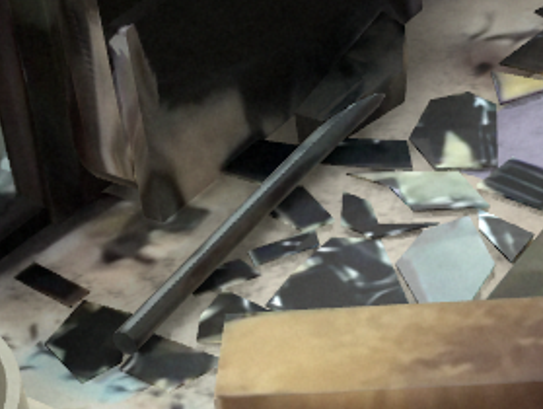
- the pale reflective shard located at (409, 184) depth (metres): 0.817
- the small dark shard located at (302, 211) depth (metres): 0.812
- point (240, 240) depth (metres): 0.796
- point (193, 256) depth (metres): 0.782
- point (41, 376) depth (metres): 0.755
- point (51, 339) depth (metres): 0.769
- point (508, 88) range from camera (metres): 0.860
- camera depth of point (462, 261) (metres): 0.775
